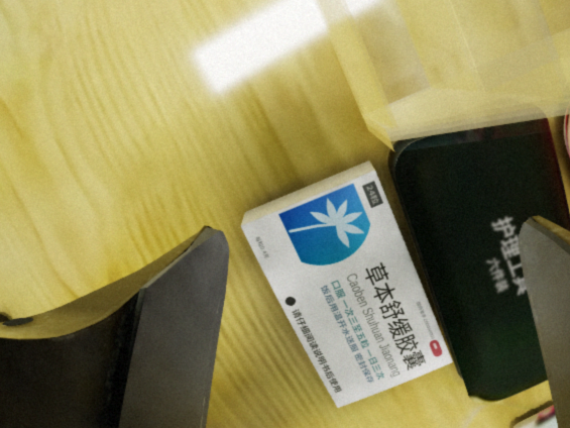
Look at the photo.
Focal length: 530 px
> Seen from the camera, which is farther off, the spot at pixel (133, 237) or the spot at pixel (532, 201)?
My answer is the spot at pixel (133, 237).
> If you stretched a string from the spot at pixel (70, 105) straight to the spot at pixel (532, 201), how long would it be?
Estimated: 25.7 cm.
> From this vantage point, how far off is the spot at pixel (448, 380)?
Somewhere near 32.6 cm.
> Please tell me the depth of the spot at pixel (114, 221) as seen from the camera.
The spot at pixel (114, 221) sits about 29.8 cm away.
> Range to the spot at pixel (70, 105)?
That's 27.8 cm.
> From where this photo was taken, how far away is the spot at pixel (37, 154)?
It's roughly 28.7 cm from the lens.
